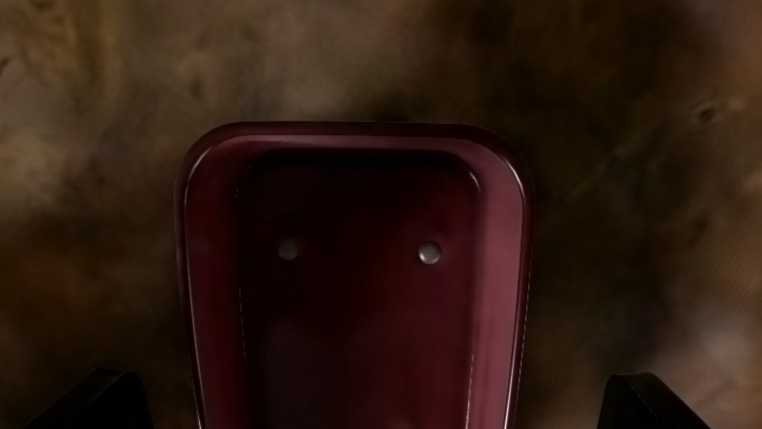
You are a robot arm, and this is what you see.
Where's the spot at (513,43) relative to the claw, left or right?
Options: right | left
right
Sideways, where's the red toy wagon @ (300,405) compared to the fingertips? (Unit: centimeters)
Left by 1.4 centimeters.
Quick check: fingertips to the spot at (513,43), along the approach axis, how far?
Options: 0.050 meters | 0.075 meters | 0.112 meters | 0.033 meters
0.033 meters
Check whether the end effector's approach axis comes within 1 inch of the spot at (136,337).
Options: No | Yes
No
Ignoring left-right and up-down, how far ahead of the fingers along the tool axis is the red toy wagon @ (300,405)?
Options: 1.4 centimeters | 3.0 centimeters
1.4 centimeters
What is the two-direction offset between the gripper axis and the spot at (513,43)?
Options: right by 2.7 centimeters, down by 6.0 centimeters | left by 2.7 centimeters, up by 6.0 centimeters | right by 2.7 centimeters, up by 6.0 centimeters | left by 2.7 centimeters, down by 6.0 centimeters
right by 2.7 centimeters, up by 6.0 centimeters
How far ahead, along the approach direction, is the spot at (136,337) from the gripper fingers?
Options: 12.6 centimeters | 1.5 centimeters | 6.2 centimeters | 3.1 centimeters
3.1 centimeters
